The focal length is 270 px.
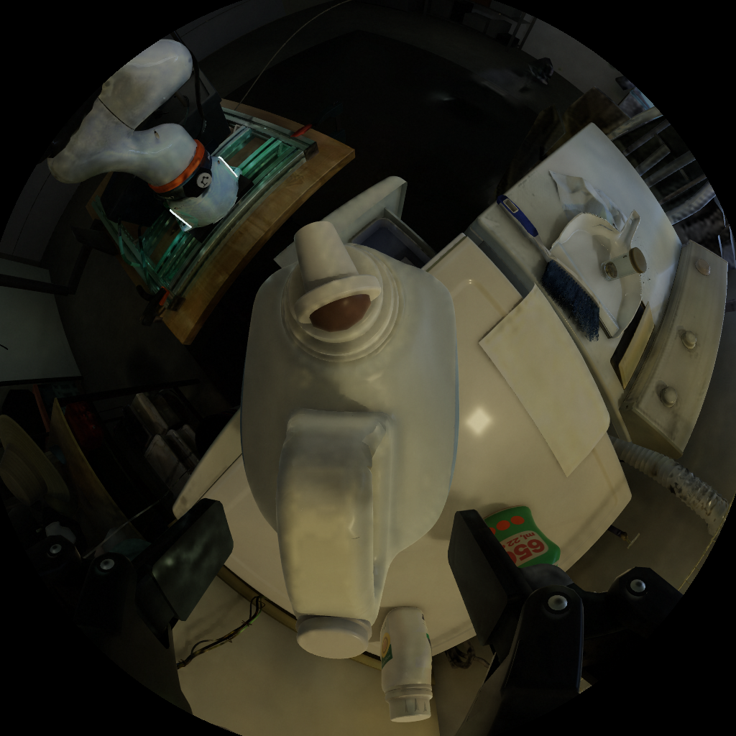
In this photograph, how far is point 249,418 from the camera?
0.158 m

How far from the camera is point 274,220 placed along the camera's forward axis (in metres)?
0.498

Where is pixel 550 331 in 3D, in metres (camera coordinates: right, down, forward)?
(0.262, -0.052, 0.321)

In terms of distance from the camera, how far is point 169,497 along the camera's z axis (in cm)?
80.1

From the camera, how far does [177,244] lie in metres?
0.467

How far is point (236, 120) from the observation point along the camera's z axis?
44.1 cm

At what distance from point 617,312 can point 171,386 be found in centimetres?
174.1

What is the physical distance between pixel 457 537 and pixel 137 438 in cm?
142.5

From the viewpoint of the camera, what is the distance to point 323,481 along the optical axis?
0.082 m

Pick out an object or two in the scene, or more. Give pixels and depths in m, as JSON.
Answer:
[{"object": "blue brush", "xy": [573, 290], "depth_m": 0.369}, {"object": "white sheet", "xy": [526, 338], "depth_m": 0.324}, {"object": "large white detergent jug", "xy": [311, 399], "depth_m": 0.137}, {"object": "small white detergent bottle", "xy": [405, 647], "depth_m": 0.257}, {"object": "glass jar", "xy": [622, 263], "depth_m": 0.329}]

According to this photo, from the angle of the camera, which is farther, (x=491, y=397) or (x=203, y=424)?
(x=203, y=424)

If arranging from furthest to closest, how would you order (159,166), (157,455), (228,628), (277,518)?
(157,455) > (228,628) > (159,166) > (277,518)

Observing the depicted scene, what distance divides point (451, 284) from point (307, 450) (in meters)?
0.301

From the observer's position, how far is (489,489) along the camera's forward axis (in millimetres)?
340

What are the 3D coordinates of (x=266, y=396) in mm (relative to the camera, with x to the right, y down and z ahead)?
(-59, 17, 148)

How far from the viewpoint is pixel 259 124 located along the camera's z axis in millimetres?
453

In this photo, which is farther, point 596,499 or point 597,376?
point 597,376

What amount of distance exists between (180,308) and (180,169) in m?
0.324
